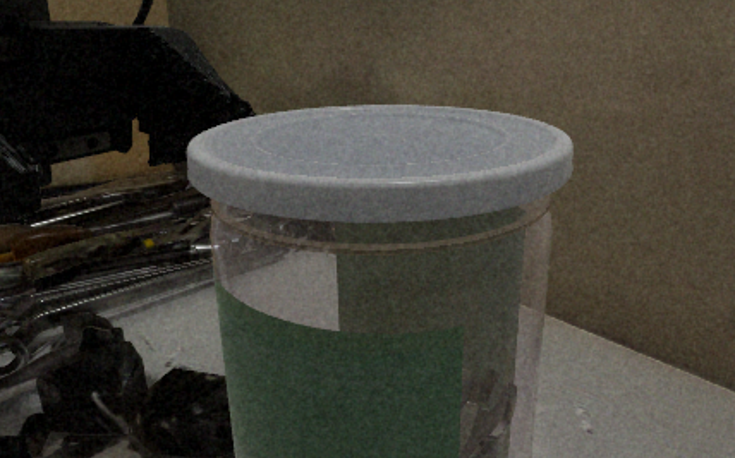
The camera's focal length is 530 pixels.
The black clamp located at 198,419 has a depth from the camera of 11.0 in.
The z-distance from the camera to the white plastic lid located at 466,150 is 4.4 in.
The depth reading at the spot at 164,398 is 11.7 in.
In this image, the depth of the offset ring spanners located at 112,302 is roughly 16.1 in.
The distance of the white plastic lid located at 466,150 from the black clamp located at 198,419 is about 8.9 in.
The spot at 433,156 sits 4.2 in from the camera.
